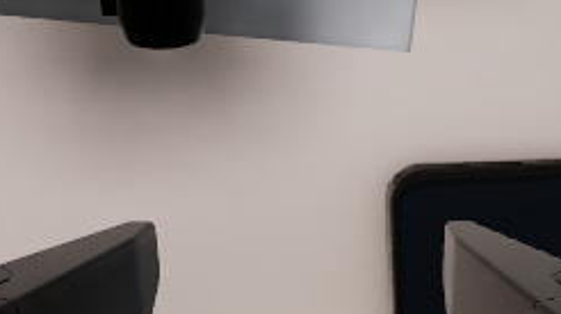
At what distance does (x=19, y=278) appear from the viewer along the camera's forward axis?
0.124m

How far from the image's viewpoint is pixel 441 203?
321 millimetres

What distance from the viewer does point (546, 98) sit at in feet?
1.023

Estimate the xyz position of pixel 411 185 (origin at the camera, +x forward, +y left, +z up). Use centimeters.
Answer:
(31.9, -4.0, -0.9)

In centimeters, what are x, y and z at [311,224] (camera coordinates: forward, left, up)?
(33.5, -1.0, -2.1)

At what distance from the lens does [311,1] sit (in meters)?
0.133

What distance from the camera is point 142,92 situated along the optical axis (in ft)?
1.047

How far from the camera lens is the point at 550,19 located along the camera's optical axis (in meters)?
0.301

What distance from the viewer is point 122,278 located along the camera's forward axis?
0.145 metres

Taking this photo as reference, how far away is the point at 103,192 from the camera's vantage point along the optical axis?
335 millimetres

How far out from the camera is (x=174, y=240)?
1.119 feet
